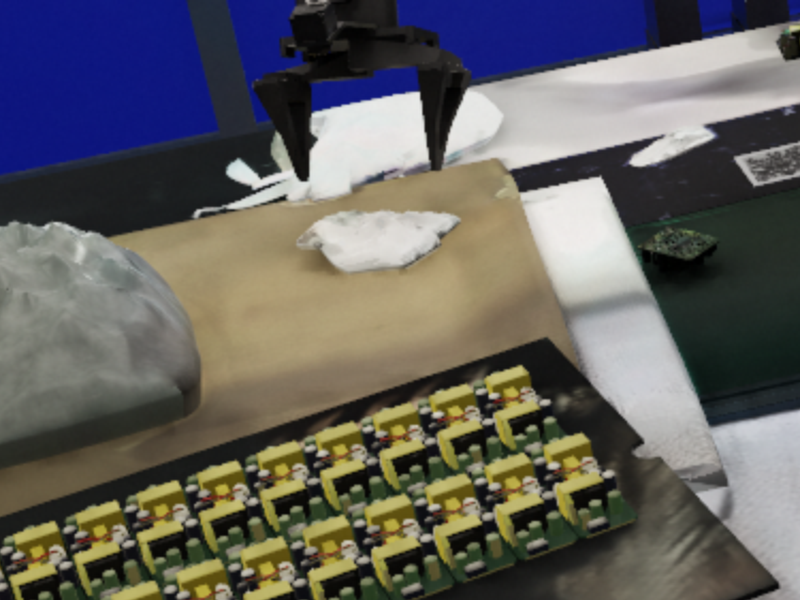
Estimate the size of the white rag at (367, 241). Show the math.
Actual size ≈ 10.5 cm
Endpoints: (297, 240), (441, 244)
Size in pixels = √((441 − 297)² + (244 − 240)²) = 144 px
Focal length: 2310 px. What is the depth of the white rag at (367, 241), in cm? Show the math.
Distance from the camera = focal length × actual size / size in pixels = 2310 × 10.5 / 144 = 168.4 cm
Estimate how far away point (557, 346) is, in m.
1.485
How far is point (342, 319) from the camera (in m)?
1.599
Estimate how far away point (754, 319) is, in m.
1.538
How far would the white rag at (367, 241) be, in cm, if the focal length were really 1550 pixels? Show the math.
Distance from the camera = focal length × actual size / size in pixels = 1550 × 10.5 / 144 = 113.0 cm
